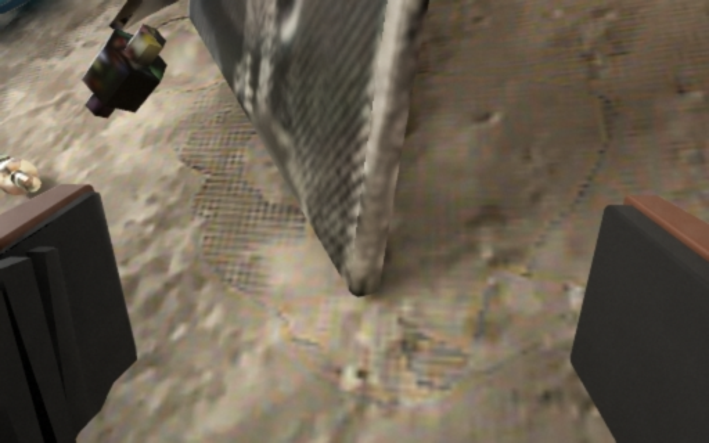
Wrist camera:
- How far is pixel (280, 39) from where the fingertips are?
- 9.8 cm
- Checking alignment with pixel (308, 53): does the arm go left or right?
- left
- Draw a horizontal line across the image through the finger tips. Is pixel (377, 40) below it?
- no
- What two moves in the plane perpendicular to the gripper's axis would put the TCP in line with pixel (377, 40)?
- right 0.3 cm; up 2.9 cm
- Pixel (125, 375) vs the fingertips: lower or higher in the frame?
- lower
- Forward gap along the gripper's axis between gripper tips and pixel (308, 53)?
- 7.6 cm
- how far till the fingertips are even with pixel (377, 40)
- 4.8 cm
